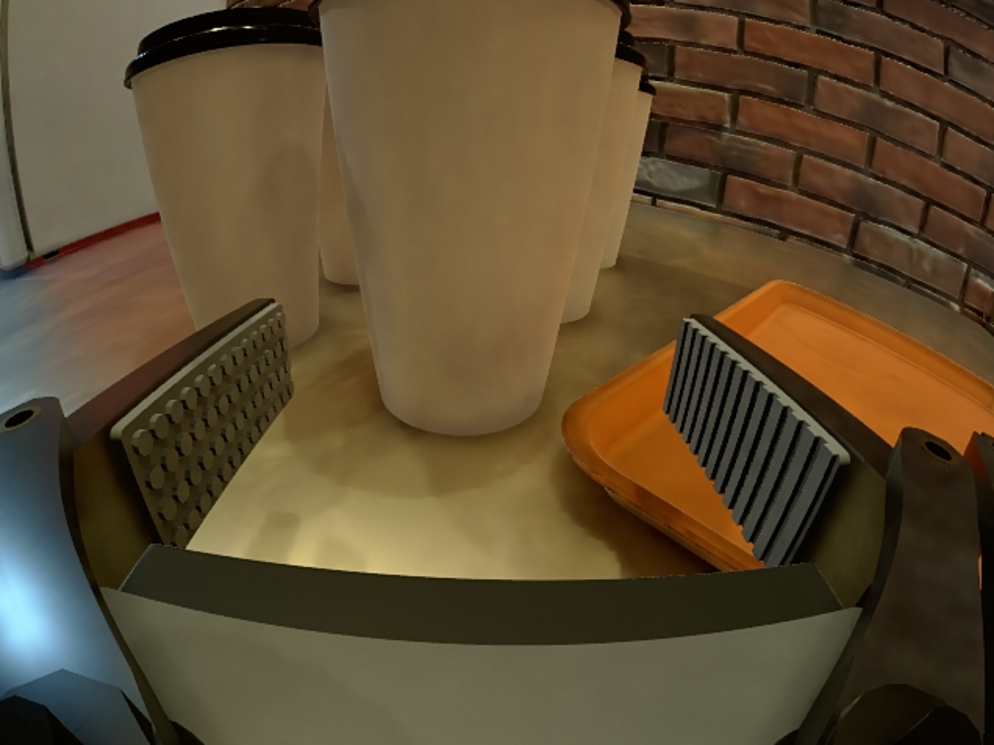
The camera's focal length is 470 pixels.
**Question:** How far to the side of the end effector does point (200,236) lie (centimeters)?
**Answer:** Left by 10.7 cm.

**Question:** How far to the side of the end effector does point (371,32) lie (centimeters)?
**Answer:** Left by 2.5 cm.

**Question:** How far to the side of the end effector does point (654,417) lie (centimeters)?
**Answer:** Right by 6.2 cm.

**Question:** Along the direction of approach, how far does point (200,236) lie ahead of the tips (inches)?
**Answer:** 2.4 in.

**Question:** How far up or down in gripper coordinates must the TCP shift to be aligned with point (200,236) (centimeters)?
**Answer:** Up by 2.3 cm.

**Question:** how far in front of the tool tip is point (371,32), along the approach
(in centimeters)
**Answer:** 0.7 cm.

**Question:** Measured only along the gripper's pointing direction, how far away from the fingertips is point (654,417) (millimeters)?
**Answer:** 36 mm.

